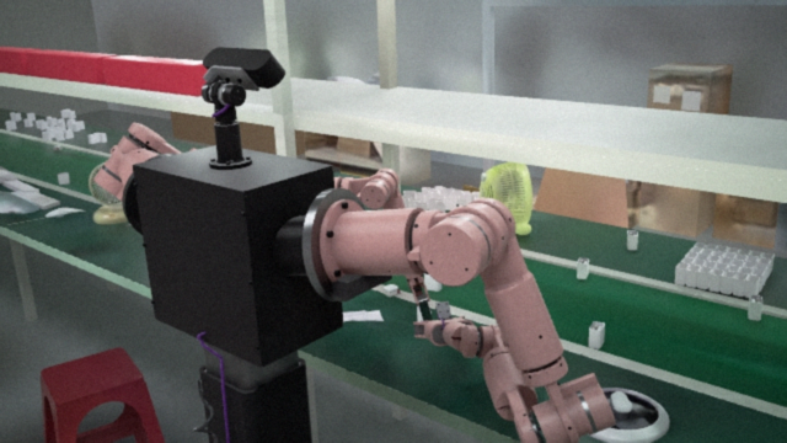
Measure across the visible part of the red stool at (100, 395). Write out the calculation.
Actual size ≈ 32.7 cm
Endpoints: (42, 395), (150, 395)
Apparent size = 150 - 42 = 108 px
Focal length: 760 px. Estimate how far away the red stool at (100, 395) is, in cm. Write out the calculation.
Distance from the camera = focal length · actual size / apparent size = 760 · 32.7 / 108 = 230.1 cm
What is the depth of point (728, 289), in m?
1.905
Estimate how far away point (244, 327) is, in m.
1.162
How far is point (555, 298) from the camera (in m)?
1.950
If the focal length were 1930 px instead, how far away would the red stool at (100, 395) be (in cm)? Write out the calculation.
Distance from the camera = focal length · actual size / apparent size = 1930 · 32.7 / 108 = 584.4 cm
